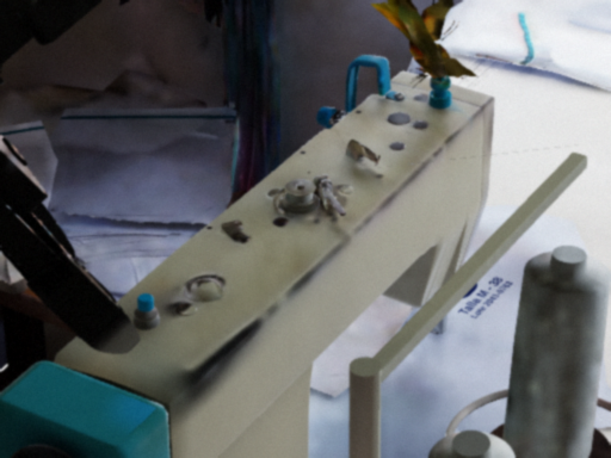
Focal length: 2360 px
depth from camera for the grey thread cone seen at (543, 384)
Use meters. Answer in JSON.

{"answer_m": 1.38}

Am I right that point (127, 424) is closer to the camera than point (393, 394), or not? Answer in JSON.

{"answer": true}

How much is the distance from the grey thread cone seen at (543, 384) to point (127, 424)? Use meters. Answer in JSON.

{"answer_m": 0.28}

